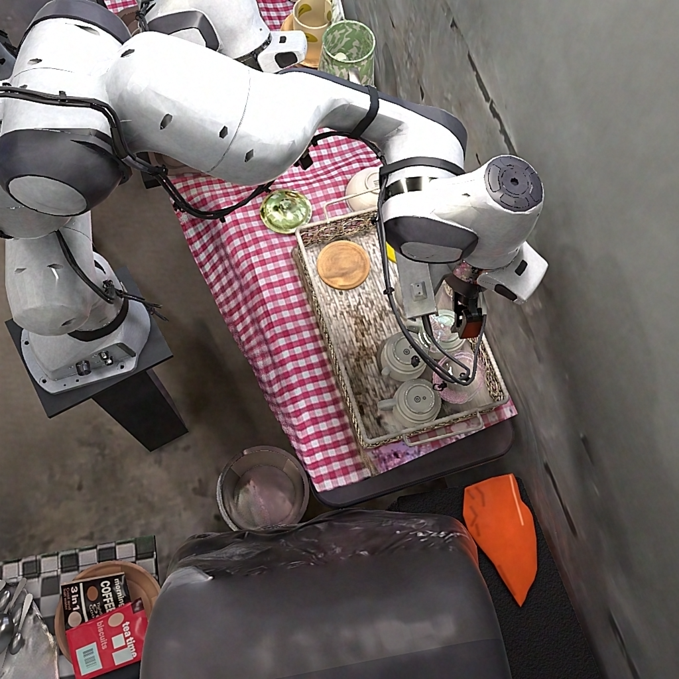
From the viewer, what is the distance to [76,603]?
1.405 meters

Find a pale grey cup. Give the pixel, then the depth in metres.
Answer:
(416, 408), 1.194 metres

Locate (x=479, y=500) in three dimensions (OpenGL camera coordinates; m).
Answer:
(0.245, -0.280, -1.258)

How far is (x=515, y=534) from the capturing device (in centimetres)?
123.8

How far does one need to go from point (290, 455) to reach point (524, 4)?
3.690ft

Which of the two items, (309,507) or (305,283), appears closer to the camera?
(305,283)

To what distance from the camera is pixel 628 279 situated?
2.611 feet

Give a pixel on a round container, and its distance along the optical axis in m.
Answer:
(259, 502), 1.721 m

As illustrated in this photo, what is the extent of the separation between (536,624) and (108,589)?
814 millimetres

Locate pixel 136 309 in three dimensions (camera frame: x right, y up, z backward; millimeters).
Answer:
(-352, 51, -1250)

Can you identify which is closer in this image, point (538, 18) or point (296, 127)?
point (296, 127)

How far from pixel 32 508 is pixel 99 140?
4.957 ft

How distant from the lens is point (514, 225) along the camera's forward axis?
30.75 inches

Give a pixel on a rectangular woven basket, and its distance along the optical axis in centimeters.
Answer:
(363, 330), 129.3 centimeters

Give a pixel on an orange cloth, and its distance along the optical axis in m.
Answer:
[500, 540], 1.234 m

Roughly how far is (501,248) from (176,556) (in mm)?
759

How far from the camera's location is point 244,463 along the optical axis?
1710mm

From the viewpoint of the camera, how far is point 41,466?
192.0 centimetres

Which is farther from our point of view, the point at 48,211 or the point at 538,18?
the point at 538,18

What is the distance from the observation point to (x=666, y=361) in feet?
2.528

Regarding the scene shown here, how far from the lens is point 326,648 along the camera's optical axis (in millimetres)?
867
